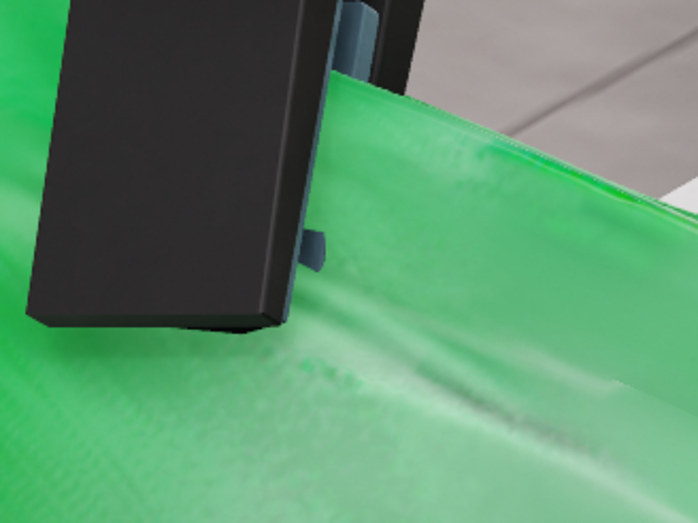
If you measured straight from the point at (113, 262) to the point at (390, 54) with a ruler, what would you get? [centimetres] Answer: 3.9 centimetres
Distance of the point at (645, 398) from the lens? [centimetres] Answer: 48.1 centimetres
Give an estimate of the distance between the point at (220, 409) and the point at (592, 341). [centimetres] Answer: 4.1 centimetres
Compute the depth of the point at (113, 262) in camera coordinates. [centimetres] Answer: 49.7 centimetres
